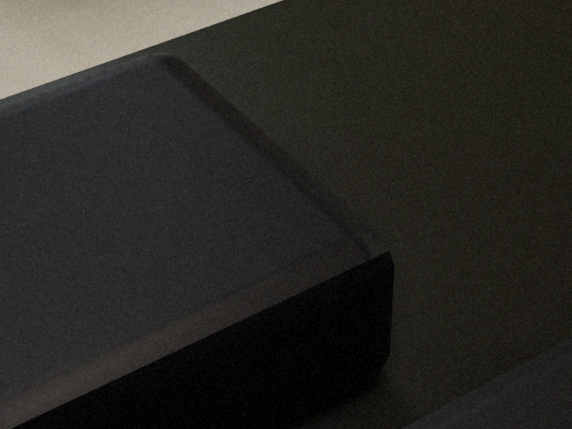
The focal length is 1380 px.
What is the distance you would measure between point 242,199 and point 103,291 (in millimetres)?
47

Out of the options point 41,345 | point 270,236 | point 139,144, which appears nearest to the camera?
point 41,345

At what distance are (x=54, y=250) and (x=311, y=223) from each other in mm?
63

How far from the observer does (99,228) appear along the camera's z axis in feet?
1.116

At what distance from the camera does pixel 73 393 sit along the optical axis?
300 millimetres

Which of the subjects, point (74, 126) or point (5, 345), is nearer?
point (5, 345)

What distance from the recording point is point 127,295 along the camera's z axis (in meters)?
0.321

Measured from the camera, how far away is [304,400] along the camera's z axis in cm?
34.6

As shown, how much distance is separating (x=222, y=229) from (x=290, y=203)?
19mm

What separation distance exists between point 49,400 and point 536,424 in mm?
104

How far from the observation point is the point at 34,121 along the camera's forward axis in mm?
376

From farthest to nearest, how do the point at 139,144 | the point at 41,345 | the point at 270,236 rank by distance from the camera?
the point at 139,144 → the point at 270,236 → the point at 41,345

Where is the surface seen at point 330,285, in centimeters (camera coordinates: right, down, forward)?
(1.1, 1.7, 32.9)

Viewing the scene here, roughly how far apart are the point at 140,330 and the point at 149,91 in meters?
0.096

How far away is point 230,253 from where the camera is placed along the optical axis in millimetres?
332

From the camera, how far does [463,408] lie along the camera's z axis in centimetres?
28.1

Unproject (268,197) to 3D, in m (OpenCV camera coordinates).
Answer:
(-0.004, -0.004, 0.349)

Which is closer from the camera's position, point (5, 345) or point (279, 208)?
point (5, 345)

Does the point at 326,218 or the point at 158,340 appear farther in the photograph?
the point at 326,218

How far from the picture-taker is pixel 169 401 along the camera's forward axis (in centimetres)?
31.5

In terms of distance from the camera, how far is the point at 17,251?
1.096ft

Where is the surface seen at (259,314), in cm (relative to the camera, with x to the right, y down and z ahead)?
(-0.6, 2.3, 32.0)
